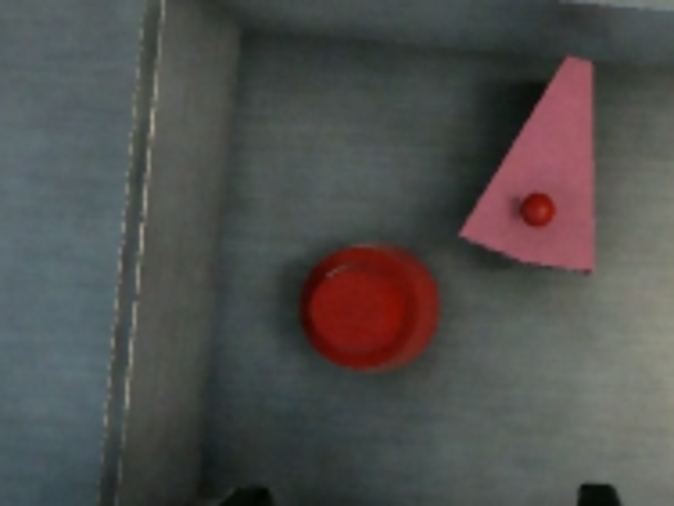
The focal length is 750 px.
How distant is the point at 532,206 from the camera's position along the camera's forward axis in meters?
0.160

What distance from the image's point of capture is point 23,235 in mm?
181

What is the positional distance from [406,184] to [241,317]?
0.056m

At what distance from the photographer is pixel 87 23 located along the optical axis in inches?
7.06

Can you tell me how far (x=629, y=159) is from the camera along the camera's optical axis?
185mm

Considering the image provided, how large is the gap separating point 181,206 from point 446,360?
0.073 meters

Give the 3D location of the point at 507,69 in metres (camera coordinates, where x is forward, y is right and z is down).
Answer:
(0.195, 0.045, -0.048)

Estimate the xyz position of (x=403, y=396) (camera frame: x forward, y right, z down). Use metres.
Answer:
(0.198, 0.018, 0.038)

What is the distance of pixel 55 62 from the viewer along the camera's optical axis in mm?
181

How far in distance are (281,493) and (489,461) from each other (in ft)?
0.182

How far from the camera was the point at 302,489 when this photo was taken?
204 millimetres

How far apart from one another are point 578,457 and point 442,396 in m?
0.039

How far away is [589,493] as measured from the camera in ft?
0.344

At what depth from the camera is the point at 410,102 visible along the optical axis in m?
0.202
